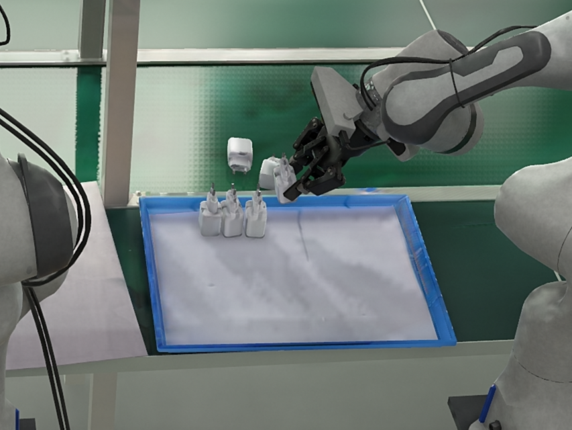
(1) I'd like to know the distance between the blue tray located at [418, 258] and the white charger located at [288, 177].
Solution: 0.8 feet
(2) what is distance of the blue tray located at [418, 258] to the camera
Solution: 8.3 feet
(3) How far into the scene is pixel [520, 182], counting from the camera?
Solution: 6.8 feet
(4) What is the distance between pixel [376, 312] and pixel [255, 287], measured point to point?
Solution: 0.6 feet
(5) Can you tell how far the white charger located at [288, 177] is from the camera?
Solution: 8.3 feet
